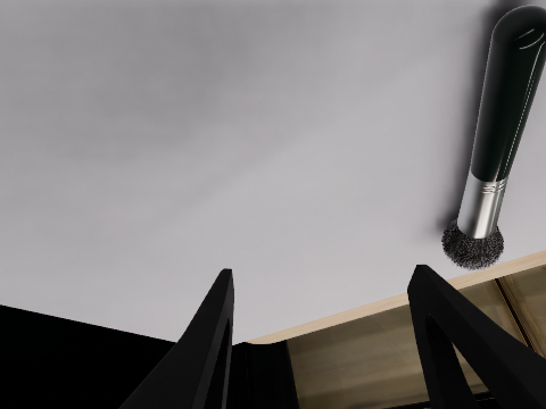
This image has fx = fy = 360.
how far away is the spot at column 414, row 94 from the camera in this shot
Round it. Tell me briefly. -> 15 centimetres, roughly.
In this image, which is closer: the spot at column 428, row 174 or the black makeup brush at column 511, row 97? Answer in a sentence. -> The black makeup brush at column 511, row 97 is nearer.
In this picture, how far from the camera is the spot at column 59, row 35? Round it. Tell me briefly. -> 11 centimetres from the camera.
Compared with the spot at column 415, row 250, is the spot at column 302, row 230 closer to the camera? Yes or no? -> yes
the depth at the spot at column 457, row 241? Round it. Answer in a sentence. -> It's 22 centimetres away.
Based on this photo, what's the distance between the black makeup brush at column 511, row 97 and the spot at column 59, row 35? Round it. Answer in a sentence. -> I'd say 15 centimetres.
